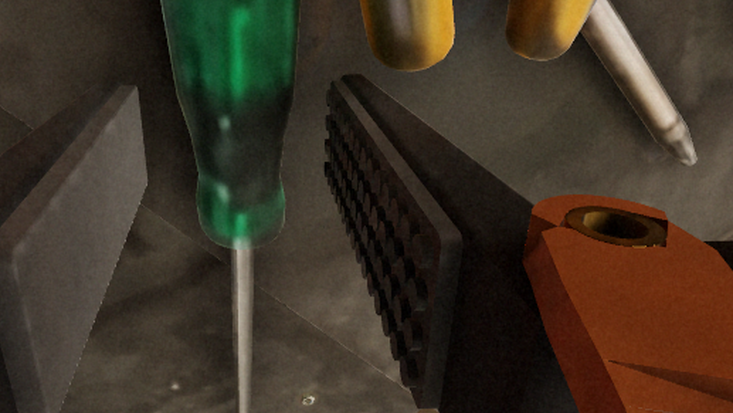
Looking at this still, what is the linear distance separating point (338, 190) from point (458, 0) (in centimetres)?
5.6

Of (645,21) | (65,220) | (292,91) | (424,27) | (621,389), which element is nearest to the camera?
(621,389)

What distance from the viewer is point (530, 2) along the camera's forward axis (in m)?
0.102

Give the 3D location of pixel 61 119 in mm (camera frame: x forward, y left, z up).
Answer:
(72, 44, 13)

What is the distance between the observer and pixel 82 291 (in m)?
0.061

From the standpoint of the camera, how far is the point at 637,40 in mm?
143

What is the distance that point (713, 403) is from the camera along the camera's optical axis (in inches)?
1.10

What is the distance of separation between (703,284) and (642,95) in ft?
0.388

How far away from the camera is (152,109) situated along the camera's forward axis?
0.386ft

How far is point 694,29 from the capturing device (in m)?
0.146

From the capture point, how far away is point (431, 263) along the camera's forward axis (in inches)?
2.07

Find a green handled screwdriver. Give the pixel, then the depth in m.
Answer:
[223,53], 0.094 m

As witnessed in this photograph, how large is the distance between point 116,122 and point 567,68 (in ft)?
0.354

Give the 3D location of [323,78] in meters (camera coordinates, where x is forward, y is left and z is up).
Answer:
(0.126, 0.011, 0.029)

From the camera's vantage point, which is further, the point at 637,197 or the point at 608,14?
the point at 637,197

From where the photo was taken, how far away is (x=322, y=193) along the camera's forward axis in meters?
0.144

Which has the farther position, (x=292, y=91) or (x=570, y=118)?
(x=570, y=118)

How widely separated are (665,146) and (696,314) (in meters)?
0.137
